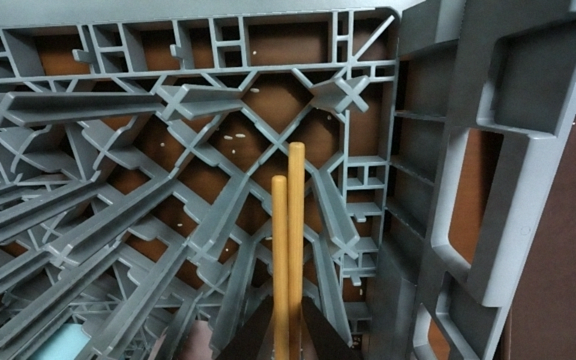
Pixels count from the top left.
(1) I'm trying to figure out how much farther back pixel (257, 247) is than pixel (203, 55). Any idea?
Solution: 0.034m
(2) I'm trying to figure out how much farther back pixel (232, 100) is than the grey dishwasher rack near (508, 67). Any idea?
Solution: 0.054m
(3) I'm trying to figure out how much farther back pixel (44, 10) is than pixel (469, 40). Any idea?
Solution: 0.039m
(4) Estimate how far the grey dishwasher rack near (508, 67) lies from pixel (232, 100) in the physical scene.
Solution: 0.119m
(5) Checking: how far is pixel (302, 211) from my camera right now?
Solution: 0.096m
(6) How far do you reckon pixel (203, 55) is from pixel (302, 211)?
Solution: 0.123m
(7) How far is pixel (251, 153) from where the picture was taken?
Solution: 0.173m
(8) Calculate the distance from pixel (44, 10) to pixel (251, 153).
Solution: 0.135m
